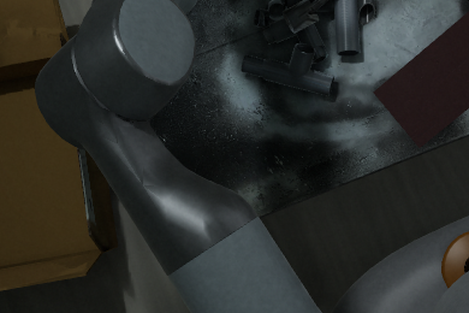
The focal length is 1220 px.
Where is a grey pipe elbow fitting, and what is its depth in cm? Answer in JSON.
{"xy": [282, 33], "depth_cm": 157.9}
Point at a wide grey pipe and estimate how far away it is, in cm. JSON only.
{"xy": [344, 0], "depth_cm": 158.0}
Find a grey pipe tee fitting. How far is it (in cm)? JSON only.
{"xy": [300, 69], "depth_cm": 155.5}
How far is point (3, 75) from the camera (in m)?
1.84
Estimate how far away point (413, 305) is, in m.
1.51
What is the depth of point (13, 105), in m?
1.86
